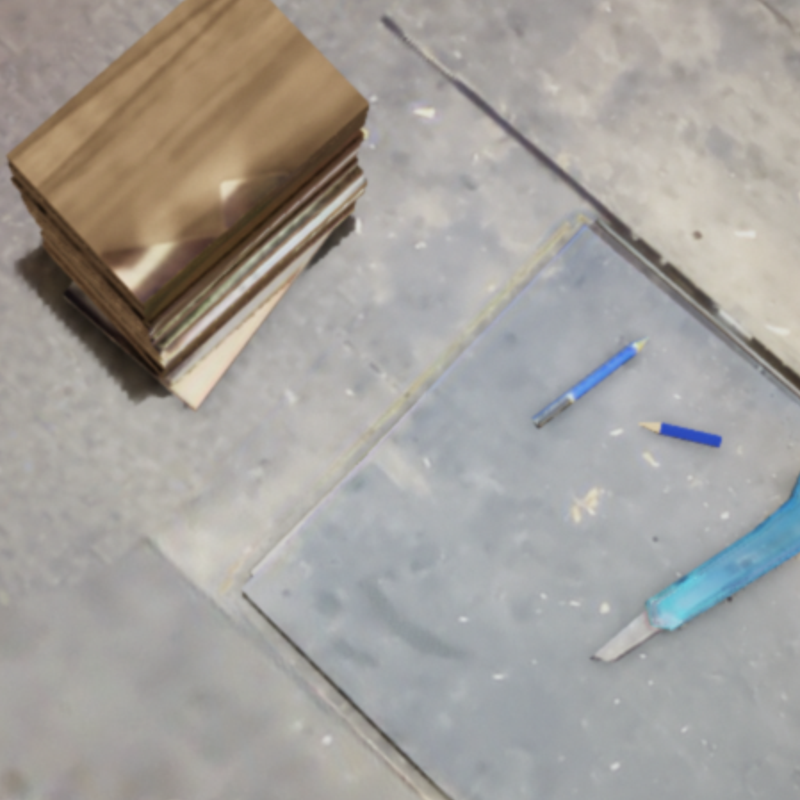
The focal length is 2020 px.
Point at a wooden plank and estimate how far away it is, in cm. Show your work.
Pixel: (154, 179)
Edges: (73, 233), (300, 32)
Apparent size = √((300 − 73)² + (233 − 32)²) = 303 px
Real size ≈ 16.6 cm
Depth = focal length × real size / apparent size = 2020 × 16.6 / 303 = 110.7 cm
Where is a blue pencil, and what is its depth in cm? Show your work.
Pixel: (555, 408)
Edges: (534, 423), (648, 337)
Apparent size = √((648 − 534)² + (423 − 337)²) = 143 px
Real size ≈ 9.2 cm
Depth = focal length × real size / apparent size = 2020 × 9.2 / 143 = 130.0 cm
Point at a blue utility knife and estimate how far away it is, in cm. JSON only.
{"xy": [695, 587], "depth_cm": 124.6}
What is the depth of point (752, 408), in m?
1.28
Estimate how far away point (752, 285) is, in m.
1.30
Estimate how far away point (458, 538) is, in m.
1.27
